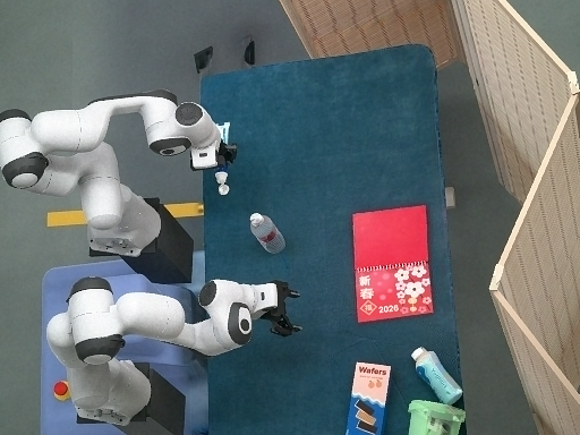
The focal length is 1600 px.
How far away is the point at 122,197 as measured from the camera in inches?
172.98

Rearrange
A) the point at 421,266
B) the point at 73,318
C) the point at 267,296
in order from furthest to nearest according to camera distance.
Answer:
1. the point at 421,266
2. the point at 267,296
3. the point at 73,318

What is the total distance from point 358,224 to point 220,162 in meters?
0.473

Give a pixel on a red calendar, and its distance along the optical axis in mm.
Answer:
(395,300), 4445 mm

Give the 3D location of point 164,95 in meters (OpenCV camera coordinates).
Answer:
(-0.333, -0.324, 4.263)

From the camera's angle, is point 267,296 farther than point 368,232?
No

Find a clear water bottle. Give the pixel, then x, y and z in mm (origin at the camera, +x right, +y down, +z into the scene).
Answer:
(274, 241), at (-43, 69, 4505)

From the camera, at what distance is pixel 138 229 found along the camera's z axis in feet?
15.077

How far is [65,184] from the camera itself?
13.985 ft

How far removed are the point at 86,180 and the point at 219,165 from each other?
366 mm

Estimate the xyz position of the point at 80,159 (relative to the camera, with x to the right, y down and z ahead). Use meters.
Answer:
(-0.565, -0.158, 4.326)

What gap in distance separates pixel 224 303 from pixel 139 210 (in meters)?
0.570

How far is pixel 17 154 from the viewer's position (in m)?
4.073

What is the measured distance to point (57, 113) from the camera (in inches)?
161.06

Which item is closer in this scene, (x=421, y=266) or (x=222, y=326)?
(x=222, y=326)

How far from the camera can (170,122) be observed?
4.201m

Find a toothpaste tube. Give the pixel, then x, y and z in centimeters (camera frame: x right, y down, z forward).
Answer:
(222,171), at (-18.8, -12.8, 445.9)

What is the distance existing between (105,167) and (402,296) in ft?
2.928

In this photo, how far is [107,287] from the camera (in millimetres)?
3934

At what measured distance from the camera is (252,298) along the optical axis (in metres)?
4.174
